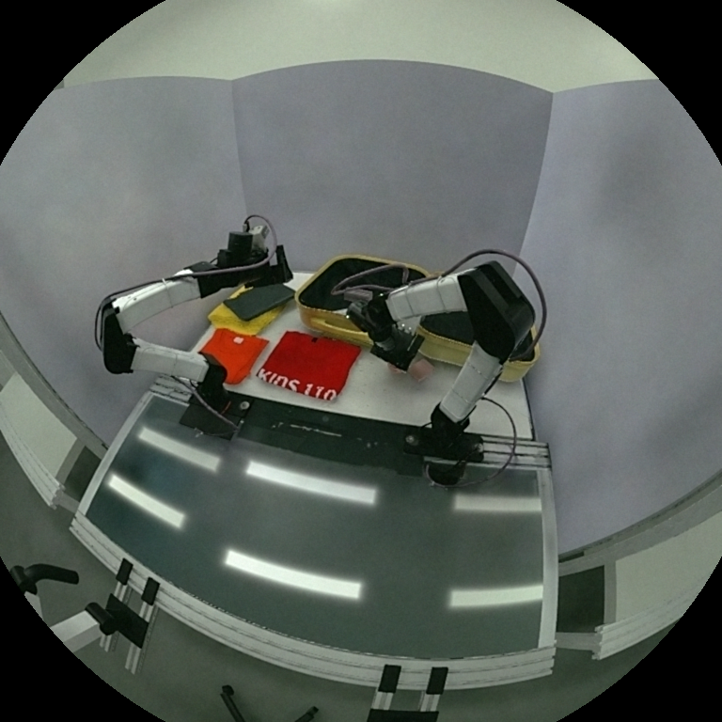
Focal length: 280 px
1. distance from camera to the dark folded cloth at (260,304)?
99.5 cm
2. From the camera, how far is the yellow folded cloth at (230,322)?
95.6 cm
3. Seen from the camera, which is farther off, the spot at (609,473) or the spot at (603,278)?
the spot at (603,278)
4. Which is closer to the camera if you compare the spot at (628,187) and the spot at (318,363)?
the spot at (628,187)
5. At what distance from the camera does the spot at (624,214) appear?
35.8 cm
